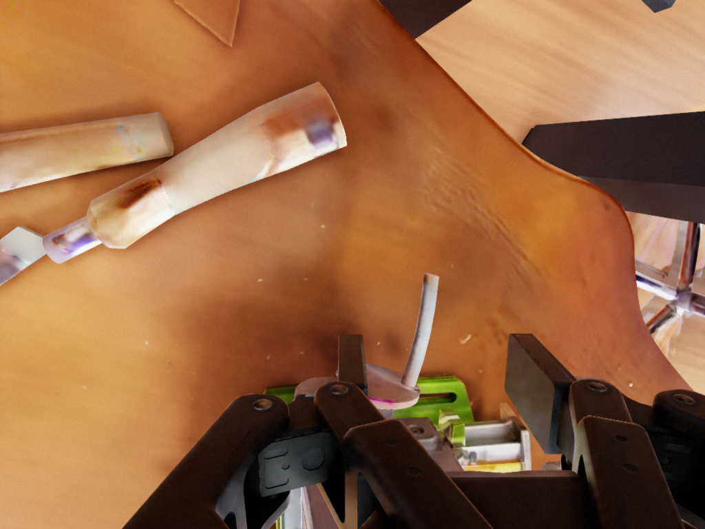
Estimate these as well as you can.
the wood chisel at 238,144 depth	24 cm.
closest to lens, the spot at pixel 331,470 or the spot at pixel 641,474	The spot at pixel 641,474.
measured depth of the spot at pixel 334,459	12 cm.
